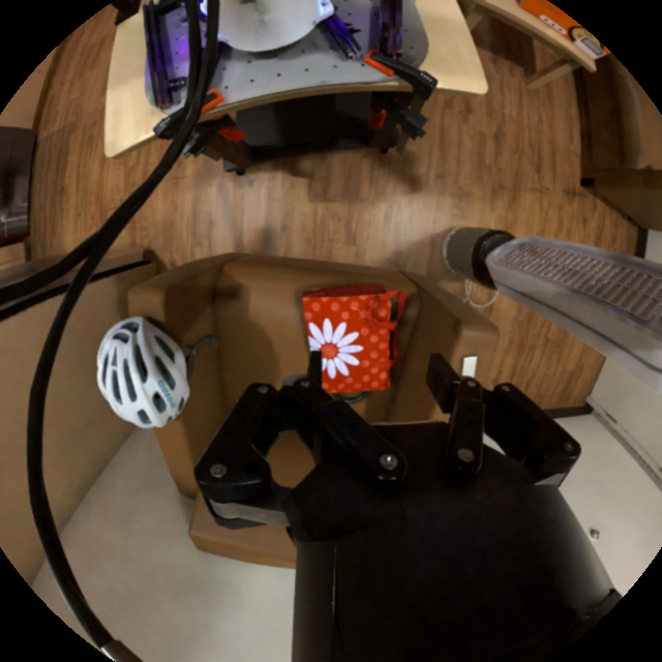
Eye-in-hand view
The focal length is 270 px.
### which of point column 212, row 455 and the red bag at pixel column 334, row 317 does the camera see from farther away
The red bag at pixel column 334, row 317

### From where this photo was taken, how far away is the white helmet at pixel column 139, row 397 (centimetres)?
39.1 cm

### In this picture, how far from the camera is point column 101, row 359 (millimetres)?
376 mm

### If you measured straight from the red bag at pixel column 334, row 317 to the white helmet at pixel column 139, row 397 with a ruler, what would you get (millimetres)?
451 mm

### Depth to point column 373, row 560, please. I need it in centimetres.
3.4 cm

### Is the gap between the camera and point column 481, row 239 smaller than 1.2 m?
Yes

